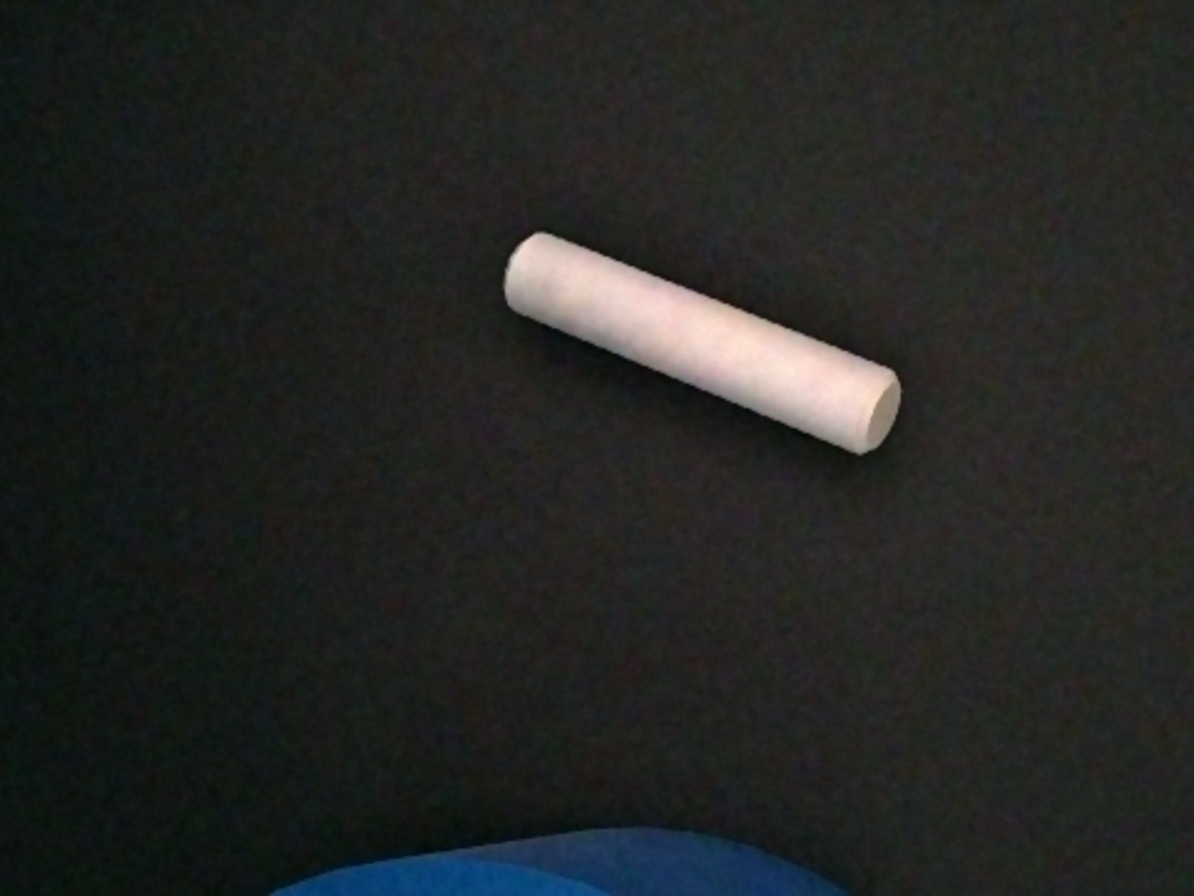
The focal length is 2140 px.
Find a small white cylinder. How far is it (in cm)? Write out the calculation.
Location: (859, 401)
Endpoints: (510, 260), (894, 420)
Size in the image = √((894 − 510)² + (420 − 260)²) = 416 px
Physical size ≈ 4.9 cm
Depth = focal length × physical size ÷ size in the image = 2140 × 4.9 ÷ 416 = 25.2 cm
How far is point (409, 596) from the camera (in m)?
0.261
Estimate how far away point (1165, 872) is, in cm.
22.4
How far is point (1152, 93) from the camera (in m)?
0.232
